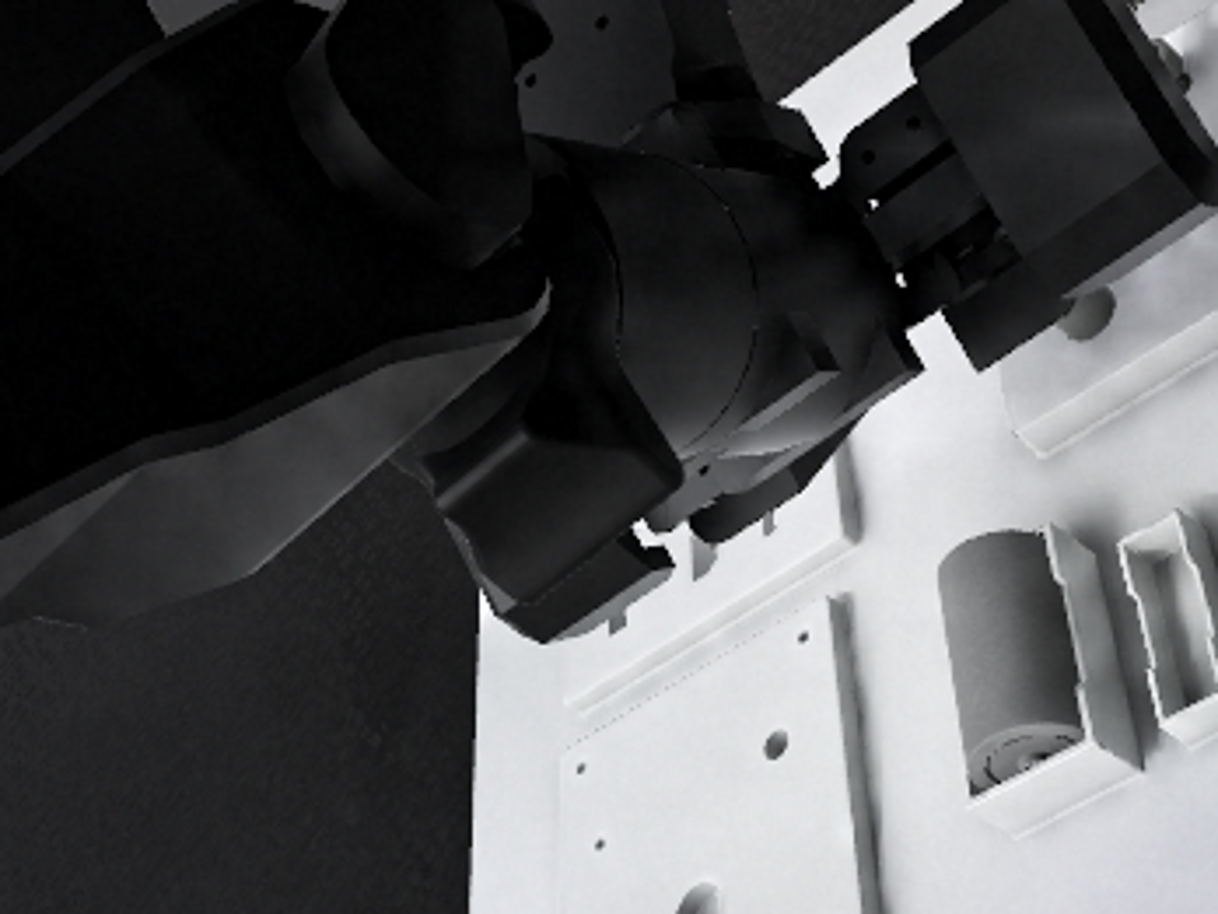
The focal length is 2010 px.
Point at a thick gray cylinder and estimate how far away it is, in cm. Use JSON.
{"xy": [988, 576], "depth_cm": 49.7}
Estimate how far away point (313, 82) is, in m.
0.250
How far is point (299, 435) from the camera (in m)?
0.238
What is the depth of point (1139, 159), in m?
0.380
